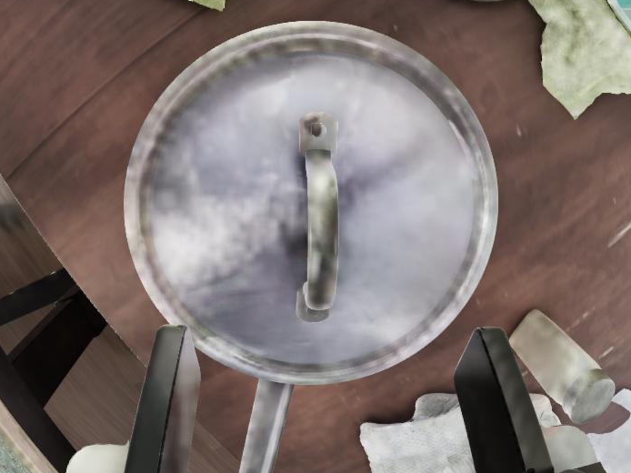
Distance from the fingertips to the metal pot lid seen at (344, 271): 0.112 m.
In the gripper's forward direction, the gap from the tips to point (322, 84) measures 0.125 m.
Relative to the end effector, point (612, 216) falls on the right.
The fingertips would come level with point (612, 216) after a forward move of 0.177 m.
